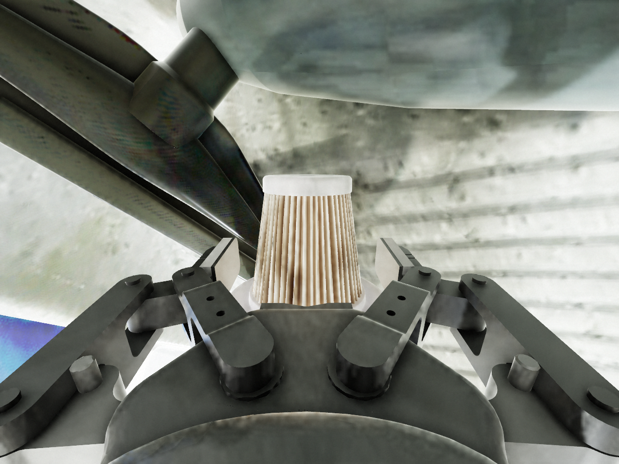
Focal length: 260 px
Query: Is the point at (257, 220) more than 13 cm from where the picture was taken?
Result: Yes
